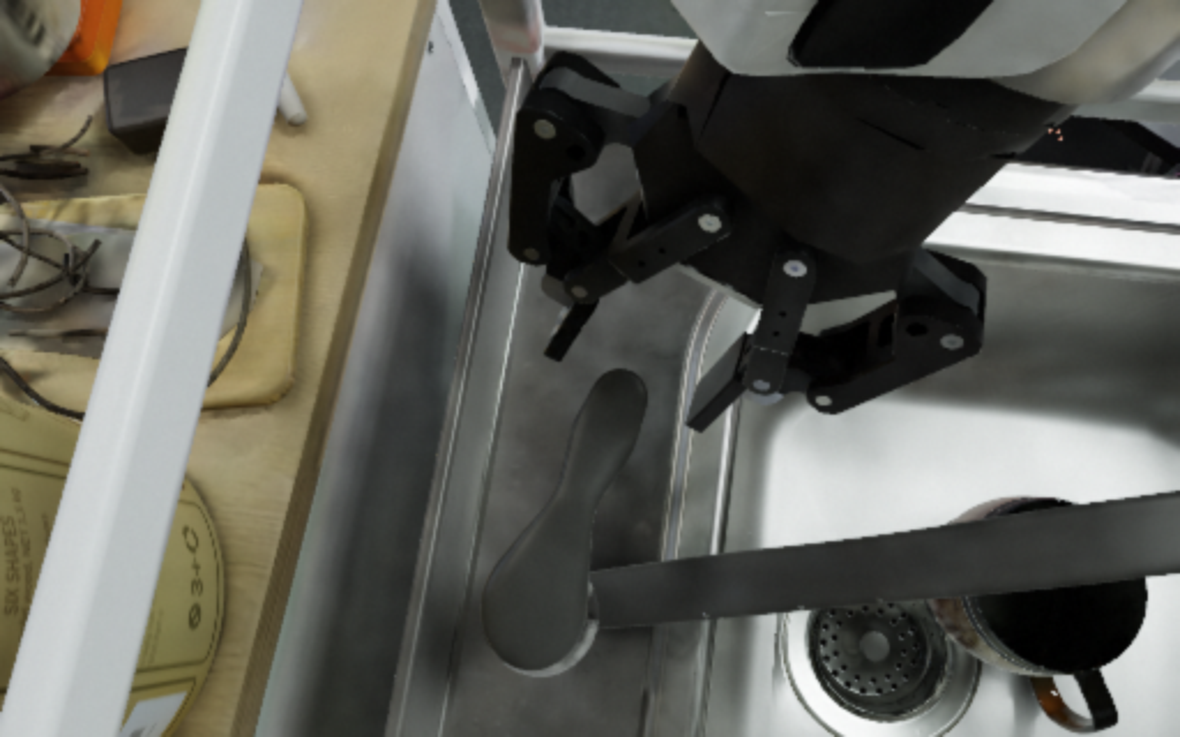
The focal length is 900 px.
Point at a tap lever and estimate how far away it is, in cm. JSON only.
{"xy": [540, 609], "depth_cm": 32.3}
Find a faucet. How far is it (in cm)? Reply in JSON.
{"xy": [952, 560], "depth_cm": 31.5}
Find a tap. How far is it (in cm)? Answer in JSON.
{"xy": [570, 662], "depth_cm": 33.4}
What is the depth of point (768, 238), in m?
0.237
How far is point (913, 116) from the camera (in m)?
0.169
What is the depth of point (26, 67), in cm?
46.2
